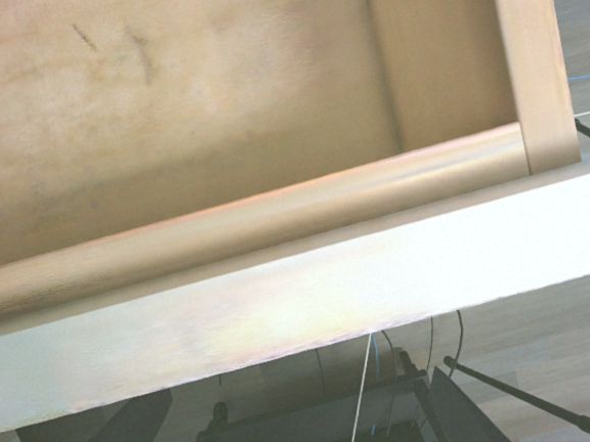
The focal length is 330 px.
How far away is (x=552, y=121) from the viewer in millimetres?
72

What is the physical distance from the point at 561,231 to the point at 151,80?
0.563ft

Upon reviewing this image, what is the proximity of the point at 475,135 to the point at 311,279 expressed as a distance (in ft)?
0.164

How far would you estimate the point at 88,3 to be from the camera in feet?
0.520

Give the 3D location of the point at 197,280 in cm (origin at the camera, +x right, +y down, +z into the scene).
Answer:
(-1.9, 1.2, 6.5)

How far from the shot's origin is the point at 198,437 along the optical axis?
2.758 ft

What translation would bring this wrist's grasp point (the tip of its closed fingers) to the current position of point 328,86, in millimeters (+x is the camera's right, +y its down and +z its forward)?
(14, -120, 50)

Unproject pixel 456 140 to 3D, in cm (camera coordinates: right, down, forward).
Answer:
(3.7, -1.8, 7.4)

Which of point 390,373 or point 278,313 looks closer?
point 278,313

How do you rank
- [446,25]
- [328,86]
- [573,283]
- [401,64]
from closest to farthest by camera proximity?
[446,25], [401,64], [328,86], [573,283]

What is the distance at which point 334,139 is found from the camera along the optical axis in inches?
6.39

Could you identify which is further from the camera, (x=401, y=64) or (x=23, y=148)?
(x=23, y=148)

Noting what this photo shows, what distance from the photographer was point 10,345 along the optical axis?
67mm

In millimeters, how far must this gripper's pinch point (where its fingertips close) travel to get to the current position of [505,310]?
1000

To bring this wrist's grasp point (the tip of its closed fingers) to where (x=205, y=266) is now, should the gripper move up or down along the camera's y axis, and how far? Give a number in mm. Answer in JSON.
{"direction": "up", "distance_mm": 44}

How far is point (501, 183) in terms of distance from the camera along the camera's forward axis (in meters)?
0.075

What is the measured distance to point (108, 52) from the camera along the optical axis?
161mm

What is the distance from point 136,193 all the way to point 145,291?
114 mm

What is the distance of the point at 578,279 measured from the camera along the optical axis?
873 millimetres

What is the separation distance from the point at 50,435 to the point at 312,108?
1311 mm

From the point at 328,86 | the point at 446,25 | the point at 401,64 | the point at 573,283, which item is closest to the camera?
the point at 446,25

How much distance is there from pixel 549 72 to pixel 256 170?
0.399ft

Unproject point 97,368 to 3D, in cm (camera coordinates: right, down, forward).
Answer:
(-3.9, 2.9, 6.7)

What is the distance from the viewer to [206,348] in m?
0.066

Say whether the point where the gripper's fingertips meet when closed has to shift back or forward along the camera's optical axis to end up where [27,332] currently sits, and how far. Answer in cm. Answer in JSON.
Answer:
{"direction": "back", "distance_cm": 4.3}

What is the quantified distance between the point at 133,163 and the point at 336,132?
10.2 centimetres

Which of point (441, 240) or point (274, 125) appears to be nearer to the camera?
point (441, 240)
